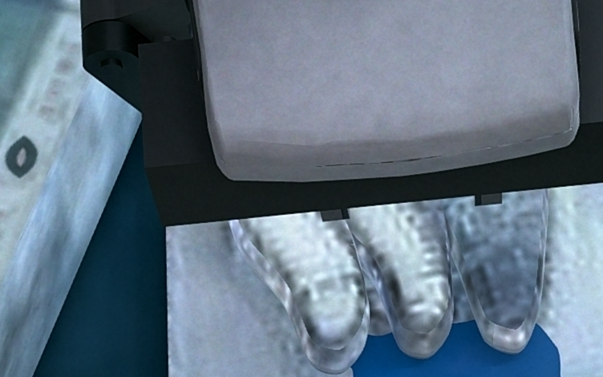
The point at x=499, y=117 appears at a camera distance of 0.47 metres.
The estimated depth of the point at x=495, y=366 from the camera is 0.71 metres.
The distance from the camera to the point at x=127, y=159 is 0.76 metres.
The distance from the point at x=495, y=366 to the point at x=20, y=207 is 0.13 metres.
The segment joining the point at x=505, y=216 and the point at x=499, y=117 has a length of 0.24 metres.
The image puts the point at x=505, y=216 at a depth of 0.71 metres.
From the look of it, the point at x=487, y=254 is 0.71 metres from the camera.
